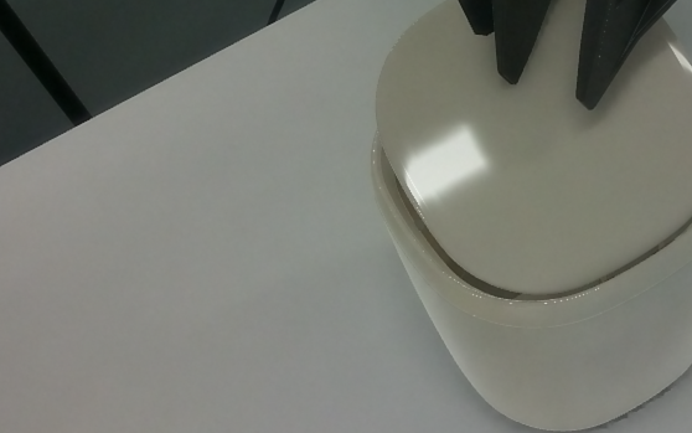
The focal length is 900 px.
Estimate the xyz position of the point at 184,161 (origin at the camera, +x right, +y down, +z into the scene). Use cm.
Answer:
(-10.0, -3.4, 58.0)

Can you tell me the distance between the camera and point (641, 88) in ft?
1.031

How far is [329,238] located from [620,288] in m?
0.239

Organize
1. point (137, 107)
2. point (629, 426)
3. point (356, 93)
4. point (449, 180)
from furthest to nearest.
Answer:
point (137, 107), point (356, 93), point (629, 426), point (449, 180)

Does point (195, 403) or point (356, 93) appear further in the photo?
point (356, 93)

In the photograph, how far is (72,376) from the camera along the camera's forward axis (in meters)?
0.514

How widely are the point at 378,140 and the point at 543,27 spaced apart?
0.081 metres

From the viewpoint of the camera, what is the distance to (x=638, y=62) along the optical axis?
31.6 cm

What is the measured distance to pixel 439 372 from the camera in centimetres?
45.2

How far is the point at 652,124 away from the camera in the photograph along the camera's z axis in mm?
312

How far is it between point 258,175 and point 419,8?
0.519ft

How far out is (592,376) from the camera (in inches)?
13.68

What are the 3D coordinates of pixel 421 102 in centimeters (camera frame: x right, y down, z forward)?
(2.7, -4.0, 31.9)

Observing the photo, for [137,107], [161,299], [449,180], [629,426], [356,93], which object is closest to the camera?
[449,180]

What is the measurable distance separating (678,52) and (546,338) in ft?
0.374

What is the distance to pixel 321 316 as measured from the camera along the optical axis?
19.29 inches

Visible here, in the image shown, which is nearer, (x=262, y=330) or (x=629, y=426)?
(x=629, y=426)

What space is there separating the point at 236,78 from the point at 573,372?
1.136ft

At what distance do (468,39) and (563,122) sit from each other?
46 millimetres

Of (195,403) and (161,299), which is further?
(161,299)

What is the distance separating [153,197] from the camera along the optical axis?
571mm

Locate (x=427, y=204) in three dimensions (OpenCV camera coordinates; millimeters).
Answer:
(28, -4, 313)

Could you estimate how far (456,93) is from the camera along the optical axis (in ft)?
1.045
